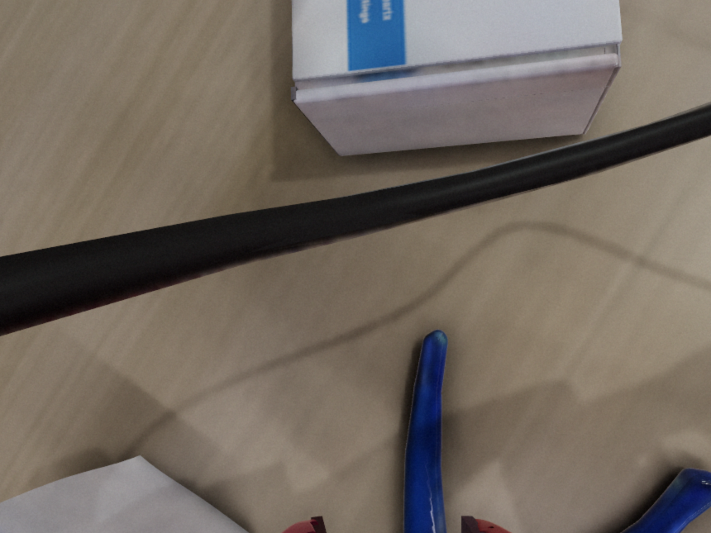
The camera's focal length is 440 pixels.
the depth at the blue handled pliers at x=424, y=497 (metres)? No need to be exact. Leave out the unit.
0.14

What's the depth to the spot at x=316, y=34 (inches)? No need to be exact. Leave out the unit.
5

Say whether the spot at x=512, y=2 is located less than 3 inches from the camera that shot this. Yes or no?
no

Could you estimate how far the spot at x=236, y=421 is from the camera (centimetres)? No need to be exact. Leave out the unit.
18

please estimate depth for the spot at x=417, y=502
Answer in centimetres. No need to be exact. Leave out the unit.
14

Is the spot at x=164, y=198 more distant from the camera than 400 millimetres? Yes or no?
no

